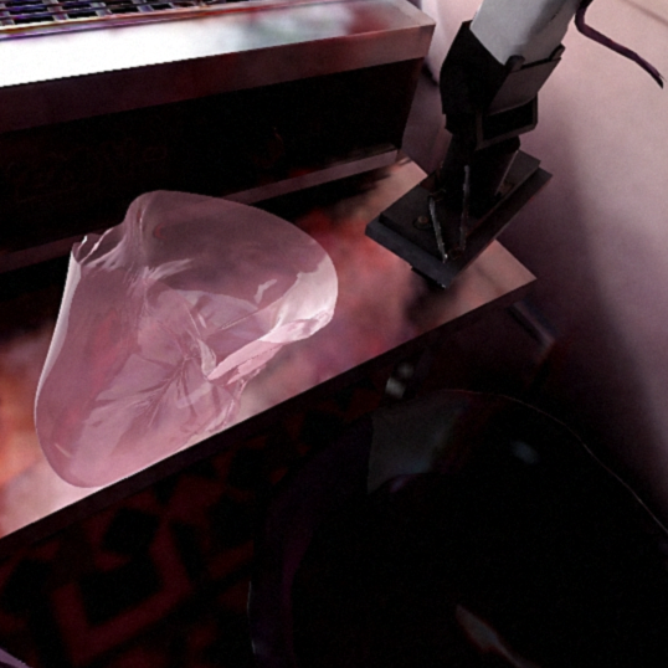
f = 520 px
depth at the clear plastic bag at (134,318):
40.0 cm
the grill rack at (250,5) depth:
54.6 cm
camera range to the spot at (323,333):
55.0 cm
